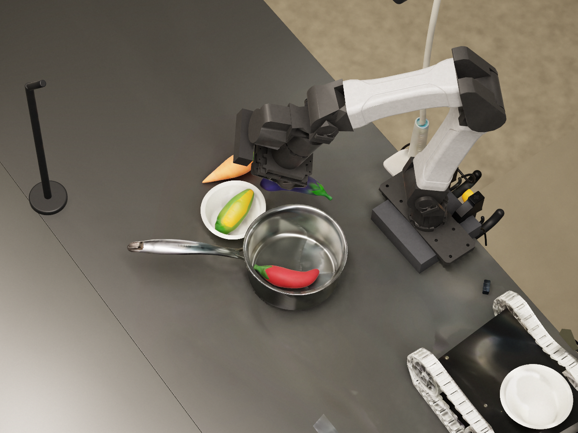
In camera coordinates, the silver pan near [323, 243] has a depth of 9.6 ft.
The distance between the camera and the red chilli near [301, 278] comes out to 9.4 ft.
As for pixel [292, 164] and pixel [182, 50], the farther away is pixel [182, 50].
